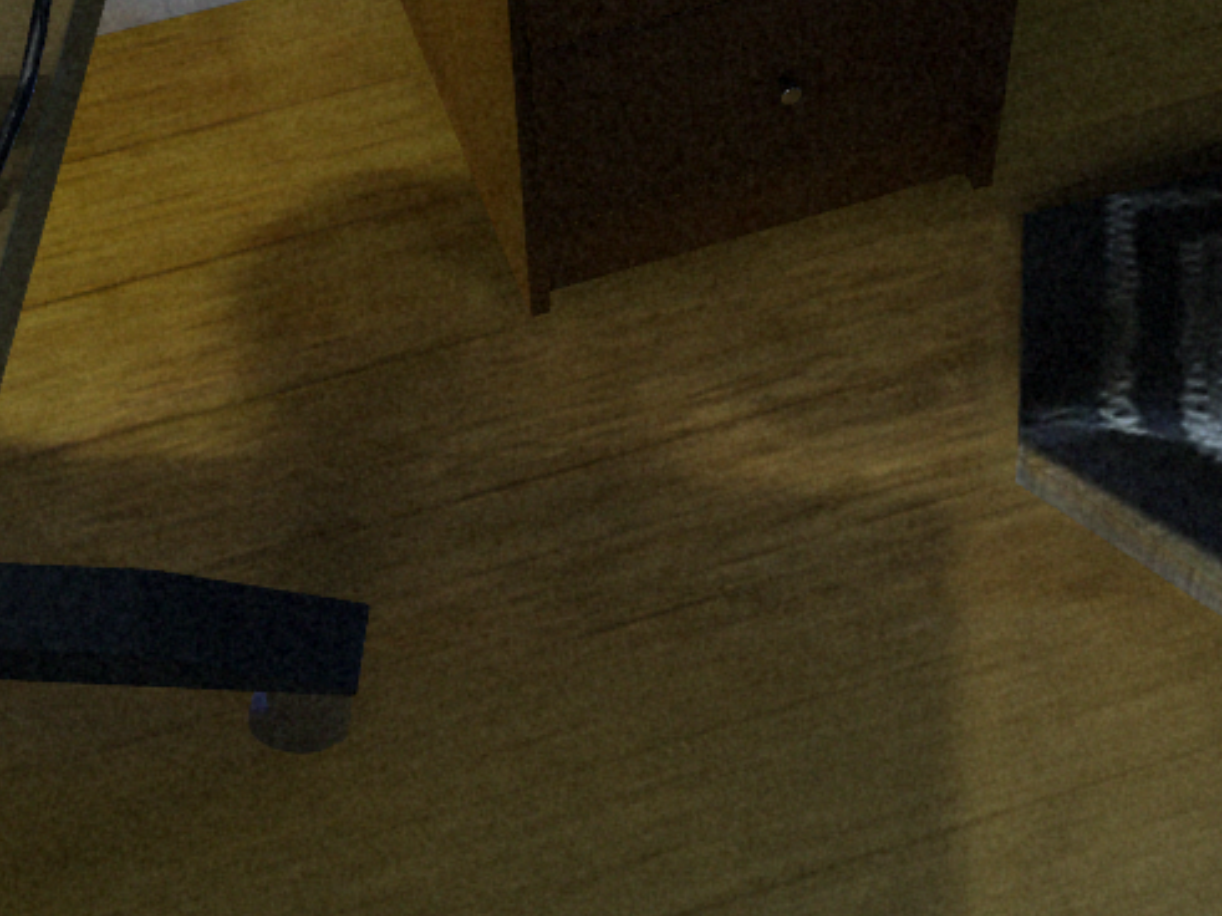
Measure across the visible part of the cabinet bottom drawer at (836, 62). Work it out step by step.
Physical span ≈ 35.3 cm
Opposite edges: (532, 139), (1014, 18)
Span in the image = √((1014 - 532)² + (139 - 18)²) = 497 px
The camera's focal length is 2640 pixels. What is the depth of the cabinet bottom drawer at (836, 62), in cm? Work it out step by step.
Depth = focal length · physical span / span in the image = 2640 · 35.3 / 497 = 187.5 cm
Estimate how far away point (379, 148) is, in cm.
202.8
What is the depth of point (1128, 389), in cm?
183.2
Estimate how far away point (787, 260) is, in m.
1.951
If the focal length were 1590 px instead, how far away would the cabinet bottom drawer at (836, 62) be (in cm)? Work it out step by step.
Depth = focal length · physical span / span in the image = 1590 · 35.3 / 497 = 112.9 cm
